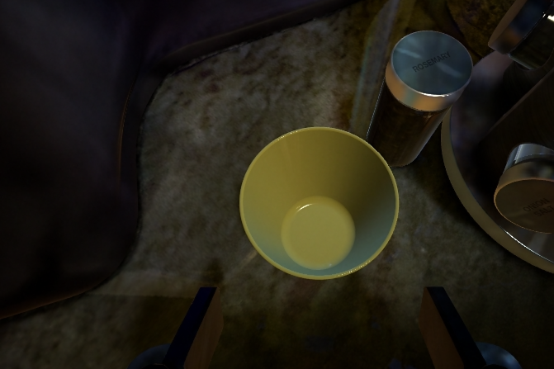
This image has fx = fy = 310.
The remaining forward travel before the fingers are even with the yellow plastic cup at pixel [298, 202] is 93 millimetres.
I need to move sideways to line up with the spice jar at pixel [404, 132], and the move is 52 millimetres to the right.
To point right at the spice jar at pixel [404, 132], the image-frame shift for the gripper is up.
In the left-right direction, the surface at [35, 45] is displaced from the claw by 154 millimetres to the left.
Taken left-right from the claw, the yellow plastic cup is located 16 millimetres to the left.
